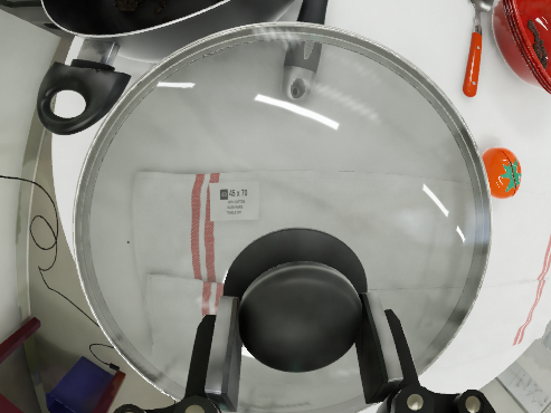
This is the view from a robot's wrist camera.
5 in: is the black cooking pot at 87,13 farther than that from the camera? yes
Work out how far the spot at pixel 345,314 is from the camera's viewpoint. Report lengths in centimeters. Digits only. 8.3
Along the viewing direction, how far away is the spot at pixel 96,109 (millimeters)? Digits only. 142
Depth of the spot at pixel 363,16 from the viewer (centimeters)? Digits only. 22.6
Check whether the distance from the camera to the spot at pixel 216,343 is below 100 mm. yes
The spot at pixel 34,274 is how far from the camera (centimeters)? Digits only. 107.7
